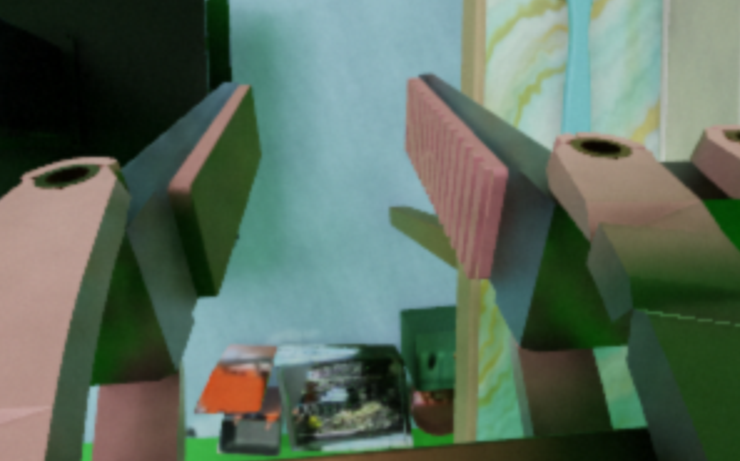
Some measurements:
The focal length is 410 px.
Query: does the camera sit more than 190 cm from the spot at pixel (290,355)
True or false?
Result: false
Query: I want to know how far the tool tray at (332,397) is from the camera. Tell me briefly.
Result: 94.3 cm, roughly.
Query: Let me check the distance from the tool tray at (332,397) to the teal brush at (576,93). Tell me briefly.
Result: Roughly 88.4 cm.
